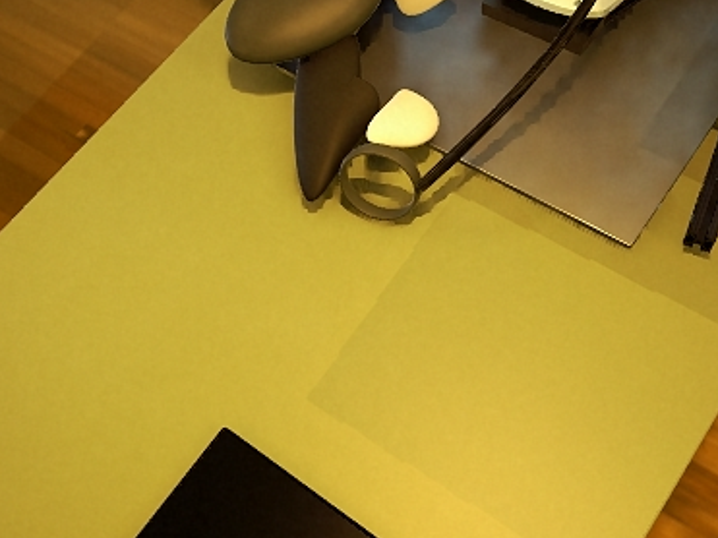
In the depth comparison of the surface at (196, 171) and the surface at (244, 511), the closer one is the surface at (244, 511).
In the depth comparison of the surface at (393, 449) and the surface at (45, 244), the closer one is the surface at (393, 449).
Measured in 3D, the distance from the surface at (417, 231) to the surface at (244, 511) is 31.4 centimeters.
